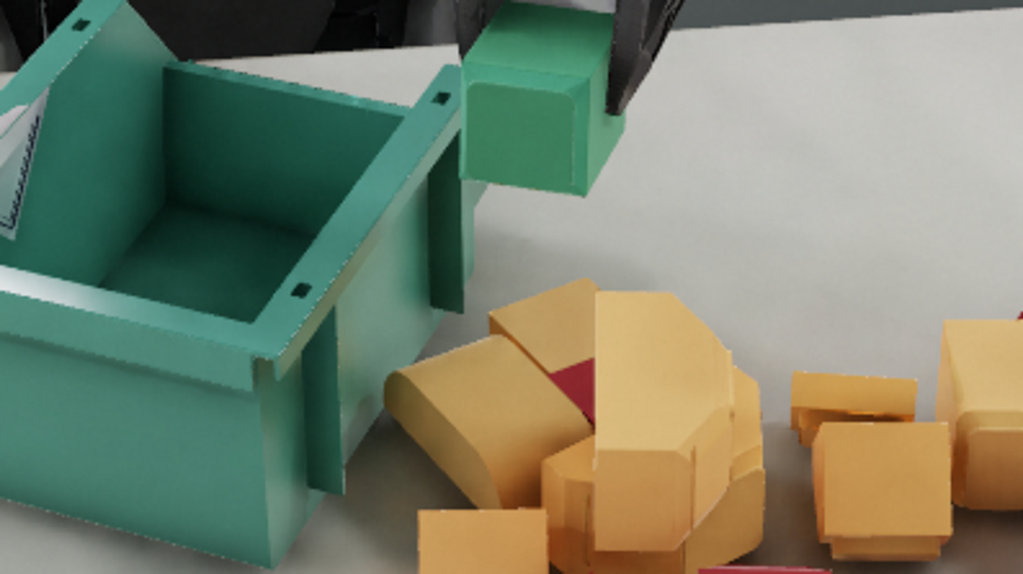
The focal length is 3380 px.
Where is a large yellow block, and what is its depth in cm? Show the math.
Location: (650, 474)
Endpoints: (595, 420), (733, 420)
Span in the image = 733 − 595 = 138 px
Actual span ≈ 3.4 cm
Distance = focal length × actual span / span in the image = 3380 × 3.4 / 138 = 83.3 cm
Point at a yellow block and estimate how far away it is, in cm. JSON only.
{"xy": [552, 315], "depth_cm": 91.1}
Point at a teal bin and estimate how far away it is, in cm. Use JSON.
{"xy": [81, 279], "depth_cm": 96.1}
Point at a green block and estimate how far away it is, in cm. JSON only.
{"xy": [565, 122], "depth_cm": 79.8}
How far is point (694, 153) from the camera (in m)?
1.013
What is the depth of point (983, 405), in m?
0.857
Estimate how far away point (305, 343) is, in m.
0.825
